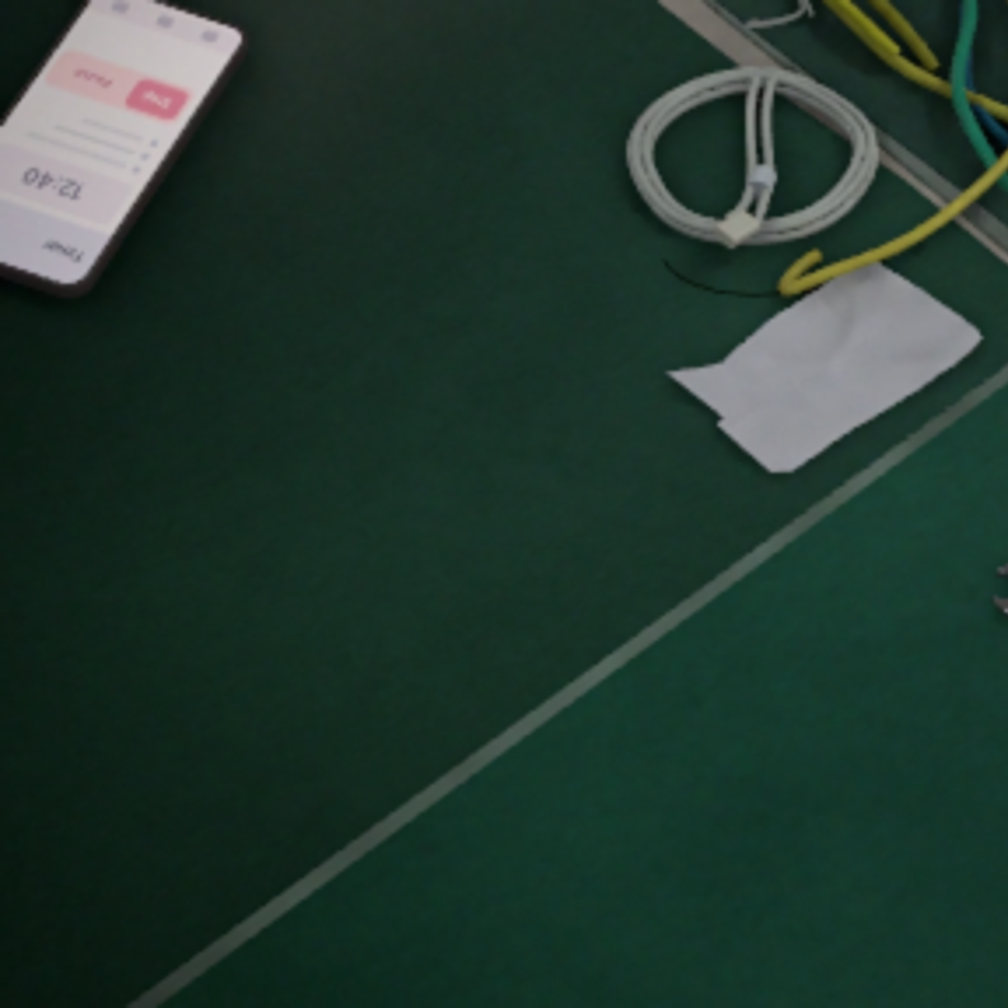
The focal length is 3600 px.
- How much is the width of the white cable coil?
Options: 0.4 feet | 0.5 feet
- 0.4 feet
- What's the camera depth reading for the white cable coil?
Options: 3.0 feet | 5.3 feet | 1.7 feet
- 5.3 feet
